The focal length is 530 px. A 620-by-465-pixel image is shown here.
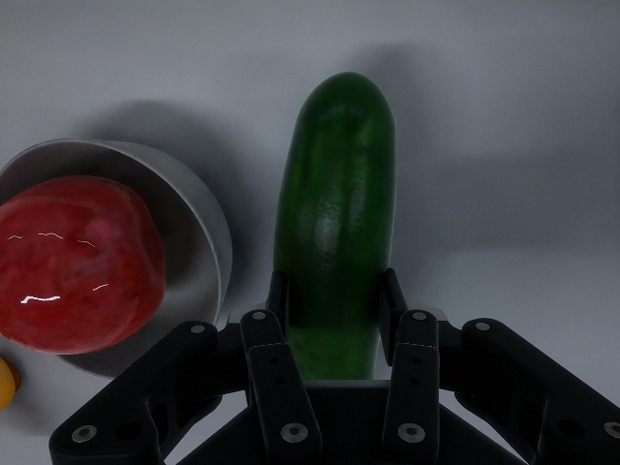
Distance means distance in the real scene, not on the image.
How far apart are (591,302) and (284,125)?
0.534 ft

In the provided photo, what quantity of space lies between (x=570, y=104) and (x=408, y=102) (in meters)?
0.065

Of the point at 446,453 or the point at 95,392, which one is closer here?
the point at 446,453

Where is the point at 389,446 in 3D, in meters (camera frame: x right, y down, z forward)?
(0.017, 0.045, 0.112)

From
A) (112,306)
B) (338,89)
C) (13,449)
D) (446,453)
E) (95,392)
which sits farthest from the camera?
(13,449)

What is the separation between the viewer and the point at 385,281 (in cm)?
19.6

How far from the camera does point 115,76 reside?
25.9 cm

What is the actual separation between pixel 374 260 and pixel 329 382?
64mm

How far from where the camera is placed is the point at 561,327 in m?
0.251

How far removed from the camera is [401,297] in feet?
0.605

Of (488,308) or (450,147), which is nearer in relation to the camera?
(450,147)

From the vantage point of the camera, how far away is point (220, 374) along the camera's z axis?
6.42 inches

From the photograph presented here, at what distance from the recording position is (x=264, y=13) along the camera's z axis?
0.763 feet

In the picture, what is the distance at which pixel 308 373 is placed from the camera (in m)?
0.213

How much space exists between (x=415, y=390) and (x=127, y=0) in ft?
0.707

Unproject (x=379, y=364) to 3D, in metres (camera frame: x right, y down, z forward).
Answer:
(0.037, 0.070, 0.281)

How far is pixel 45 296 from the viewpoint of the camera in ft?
0.687
